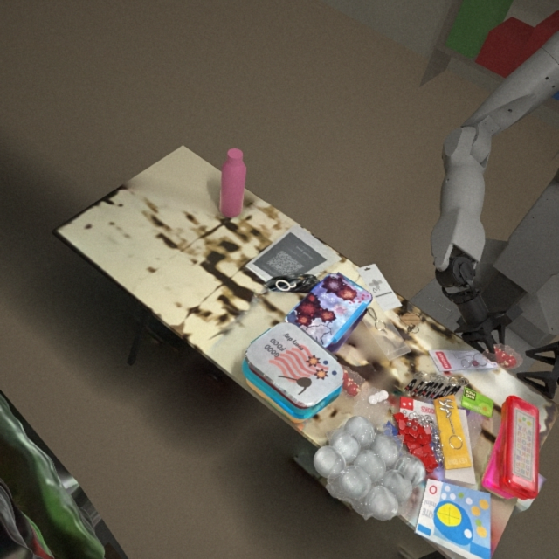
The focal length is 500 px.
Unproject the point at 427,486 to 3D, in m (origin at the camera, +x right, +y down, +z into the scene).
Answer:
(0.314, 0.437, 1.063)

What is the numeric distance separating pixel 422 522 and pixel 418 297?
1.15 metres

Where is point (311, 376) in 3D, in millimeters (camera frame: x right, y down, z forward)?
(67, 202, 1050)

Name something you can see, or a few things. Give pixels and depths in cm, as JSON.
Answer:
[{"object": "red pencil box", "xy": [522, 440], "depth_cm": 105.5}, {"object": "qr code sheet", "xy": [293, 244], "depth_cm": 142.6}, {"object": "clear plastic bag", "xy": [502, 356], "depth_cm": 112.8}]

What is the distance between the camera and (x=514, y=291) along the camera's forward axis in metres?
1.73

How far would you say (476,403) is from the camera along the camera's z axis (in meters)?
1.20

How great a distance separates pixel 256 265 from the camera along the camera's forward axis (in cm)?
136.5

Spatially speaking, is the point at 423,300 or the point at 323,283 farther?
the point at 423,300

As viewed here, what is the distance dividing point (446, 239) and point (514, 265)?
645 millimetres

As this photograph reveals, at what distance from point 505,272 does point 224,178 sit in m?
1.01

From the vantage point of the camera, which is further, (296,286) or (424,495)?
(296,286)

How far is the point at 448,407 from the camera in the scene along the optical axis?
116.2 cm

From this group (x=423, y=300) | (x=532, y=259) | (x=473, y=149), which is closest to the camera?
(x=473, y=149)

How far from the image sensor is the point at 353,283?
1.25m

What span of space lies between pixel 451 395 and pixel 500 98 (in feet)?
2.53

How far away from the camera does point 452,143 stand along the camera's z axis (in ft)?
4.39

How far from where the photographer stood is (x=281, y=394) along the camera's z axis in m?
1.06

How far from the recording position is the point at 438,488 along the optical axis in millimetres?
1063
